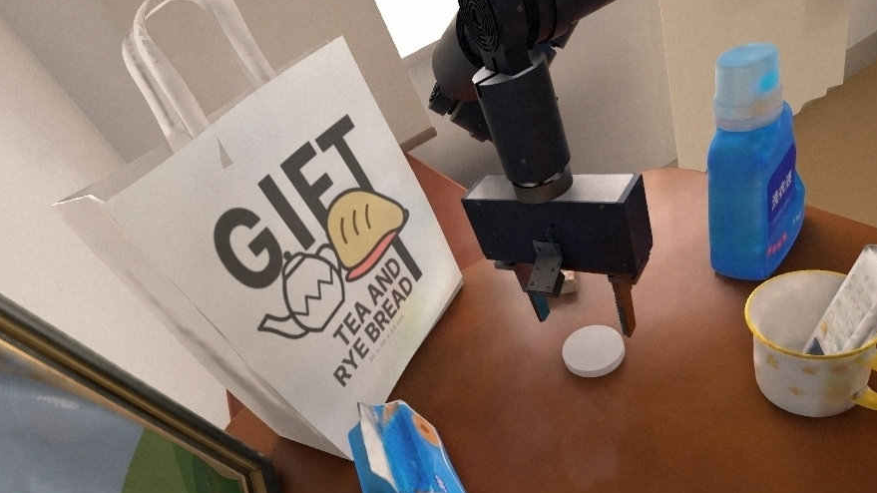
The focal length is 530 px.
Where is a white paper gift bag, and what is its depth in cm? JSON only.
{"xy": [228, 220], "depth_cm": 47.5}
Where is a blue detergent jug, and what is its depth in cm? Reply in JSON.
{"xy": [746, 209], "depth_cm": 54.0}
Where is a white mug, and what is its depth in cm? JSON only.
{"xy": [779, 299], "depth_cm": 48.2}
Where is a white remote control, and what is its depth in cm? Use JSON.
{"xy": [875, 262], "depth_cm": 40.2}
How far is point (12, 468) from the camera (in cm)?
34.8
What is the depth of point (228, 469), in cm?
56.0
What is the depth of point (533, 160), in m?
0.411
